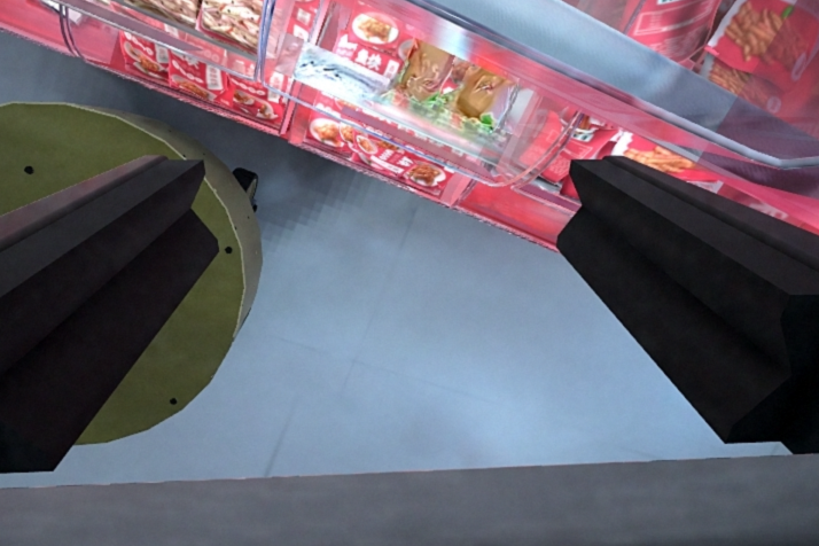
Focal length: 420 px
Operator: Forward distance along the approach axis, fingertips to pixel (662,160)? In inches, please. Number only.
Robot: 12.5
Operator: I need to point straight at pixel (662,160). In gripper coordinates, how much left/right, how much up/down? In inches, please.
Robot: 11.7 to the right / 3.3 down
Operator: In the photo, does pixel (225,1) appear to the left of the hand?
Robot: Yes.
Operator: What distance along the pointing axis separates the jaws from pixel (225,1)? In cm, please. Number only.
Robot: 33.4
